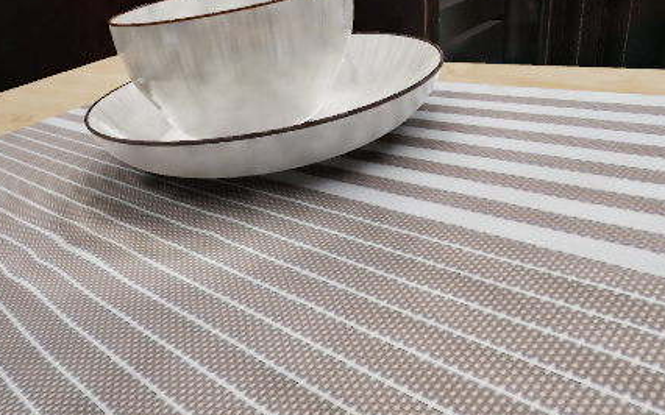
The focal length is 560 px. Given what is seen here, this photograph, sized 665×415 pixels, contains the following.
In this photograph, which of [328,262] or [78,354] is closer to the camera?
[78,354]

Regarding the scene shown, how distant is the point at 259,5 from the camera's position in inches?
8.54

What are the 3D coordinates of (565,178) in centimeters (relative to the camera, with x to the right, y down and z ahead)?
(8.4, -1.0, 22.4)

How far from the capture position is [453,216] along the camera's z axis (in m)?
0.207

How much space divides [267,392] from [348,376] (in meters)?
0.021

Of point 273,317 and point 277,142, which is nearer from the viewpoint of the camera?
point 273,317

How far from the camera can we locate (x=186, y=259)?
0.199m

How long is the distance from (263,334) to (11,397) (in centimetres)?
7.3

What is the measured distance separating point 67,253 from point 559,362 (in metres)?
0.178

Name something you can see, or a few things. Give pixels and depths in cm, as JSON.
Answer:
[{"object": "white bowl", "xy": [288, 77], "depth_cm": 23.7}]

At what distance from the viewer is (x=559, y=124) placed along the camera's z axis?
273 mm

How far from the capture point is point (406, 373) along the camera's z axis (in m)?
0.139

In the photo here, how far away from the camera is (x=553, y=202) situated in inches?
8.23

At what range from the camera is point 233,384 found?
5.49 inches

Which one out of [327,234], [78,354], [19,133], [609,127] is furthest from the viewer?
[19,133]

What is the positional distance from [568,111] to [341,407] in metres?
0.210

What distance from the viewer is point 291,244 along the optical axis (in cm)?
20.1

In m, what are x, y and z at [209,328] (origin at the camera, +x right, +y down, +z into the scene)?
(-0.038, 0.037, 0.161)
